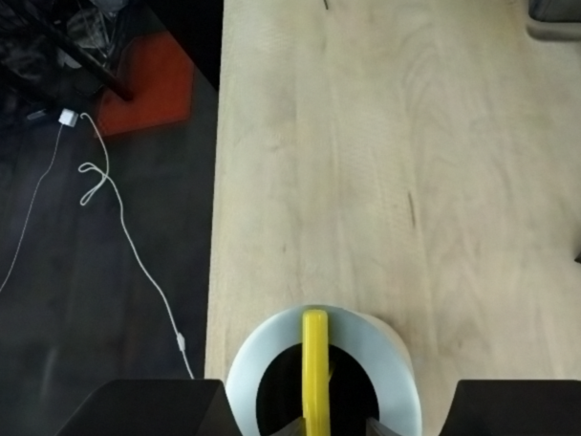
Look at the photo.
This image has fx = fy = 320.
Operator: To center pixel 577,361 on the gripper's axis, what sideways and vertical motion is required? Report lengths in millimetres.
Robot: Shift 199 mm right and 57 mm down.
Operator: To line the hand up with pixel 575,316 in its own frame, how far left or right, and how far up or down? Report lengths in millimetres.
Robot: The gripper should go 203 mm right and 27 mm down.
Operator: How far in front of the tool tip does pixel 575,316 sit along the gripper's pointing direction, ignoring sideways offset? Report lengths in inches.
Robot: I'd say 5.2 in.
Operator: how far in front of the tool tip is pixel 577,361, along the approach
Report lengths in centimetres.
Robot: About 11.2 cm.
